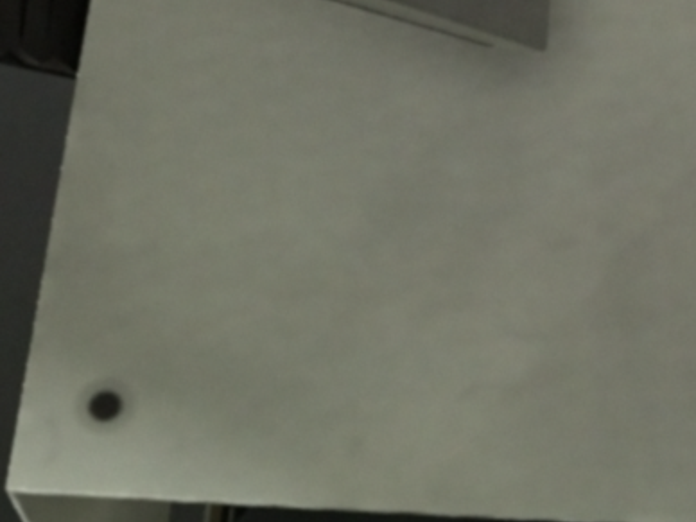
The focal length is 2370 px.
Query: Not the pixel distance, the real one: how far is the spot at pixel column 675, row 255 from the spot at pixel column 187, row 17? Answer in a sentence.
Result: I get 0.063 m.
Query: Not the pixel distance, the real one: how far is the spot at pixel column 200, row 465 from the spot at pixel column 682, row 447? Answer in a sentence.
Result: I get 0.051 m.
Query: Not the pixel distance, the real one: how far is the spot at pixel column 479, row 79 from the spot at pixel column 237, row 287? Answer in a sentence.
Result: I get 0.037 m.
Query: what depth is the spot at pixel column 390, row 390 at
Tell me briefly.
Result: Somewhere near 0.252 m.
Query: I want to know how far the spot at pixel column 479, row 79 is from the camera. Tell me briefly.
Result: 0.269 m or so.
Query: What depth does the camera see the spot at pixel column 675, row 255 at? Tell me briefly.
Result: Maybe 0.257 m.
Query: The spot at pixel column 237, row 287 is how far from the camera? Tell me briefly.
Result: Close to 0.259 m.
